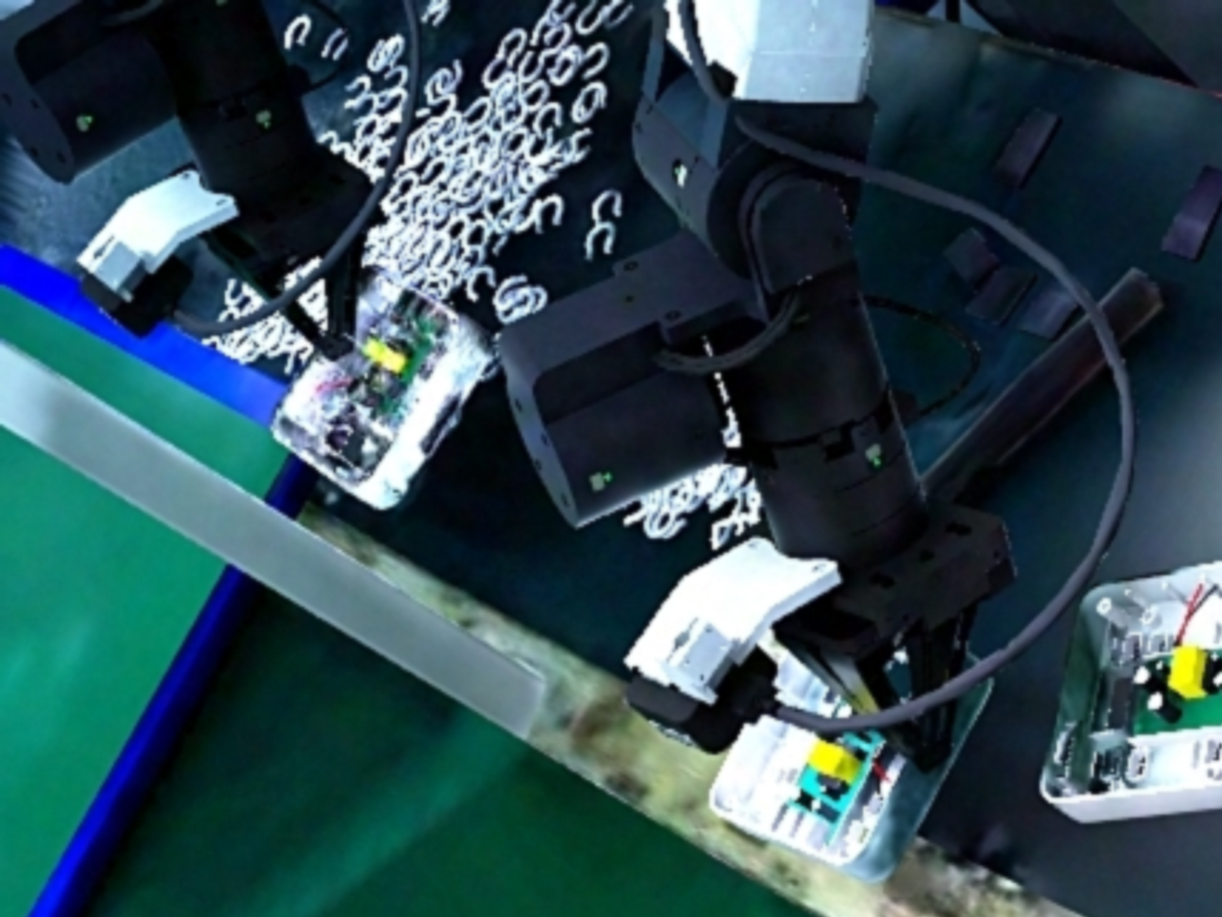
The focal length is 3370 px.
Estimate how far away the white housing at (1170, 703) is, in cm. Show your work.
Real size ≈ 10.2 cm
Edge pixels: (1151, 817), (1195, 566)
Size in the image = √((1195 − 1151)² + (817 − 566)²) = 255 px
Distance = focal length × real size ÷ size in the image = 3370 × 10.2 ÷ 255 = 134.8 cm
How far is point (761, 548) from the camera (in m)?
1.234
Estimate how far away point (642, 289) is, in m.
1.161
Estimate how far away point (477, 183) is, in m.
1.784
